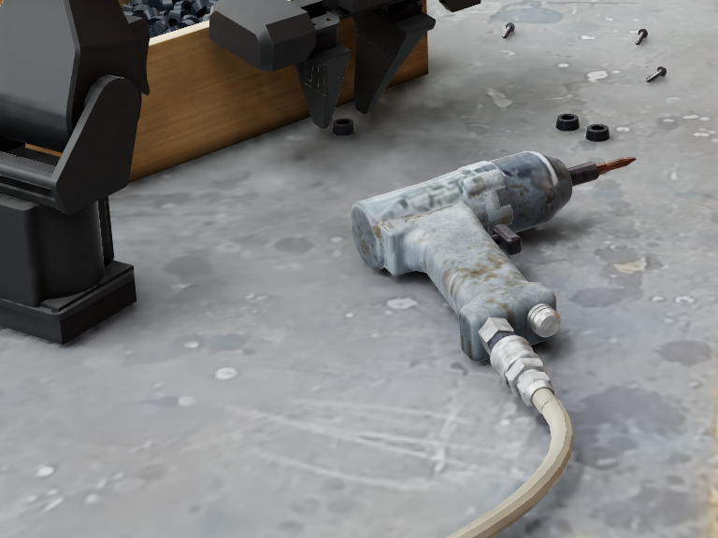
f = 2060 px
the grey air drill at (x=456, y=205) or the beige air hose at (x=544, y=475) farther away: grey air drill
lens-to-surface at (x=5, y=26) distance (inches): 42.3
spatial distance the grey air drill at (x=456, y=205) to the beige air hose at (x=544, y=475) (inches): 10.3
